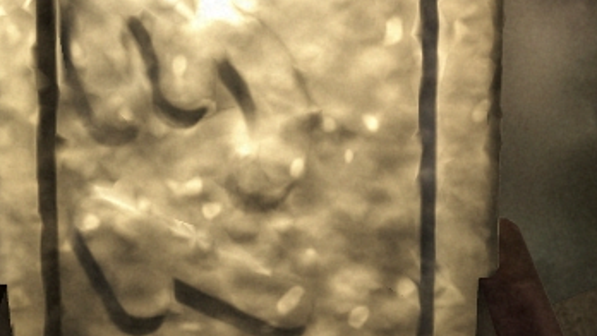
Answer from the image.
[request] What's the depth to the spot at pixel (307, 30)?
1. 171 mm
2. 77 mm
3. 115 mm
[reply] 2. 77 mm
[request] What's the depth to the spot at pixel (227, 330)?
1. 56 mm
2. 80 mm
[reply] 2. 80 mm
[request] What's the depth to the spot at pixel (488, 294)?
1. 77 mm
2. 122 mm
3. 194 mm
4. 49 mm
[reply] 1. 77 mm
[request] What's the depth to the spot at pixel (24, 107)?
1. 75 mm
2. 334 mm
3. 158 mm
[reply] 1. 75 mm
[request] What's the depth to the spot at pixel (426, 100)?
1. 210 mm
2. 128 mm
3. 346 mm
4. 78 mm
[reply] 4. 78 mm
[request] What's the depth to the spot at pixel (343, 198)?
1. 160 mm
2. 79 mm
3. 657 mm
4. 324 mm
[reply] 2. 79 mm
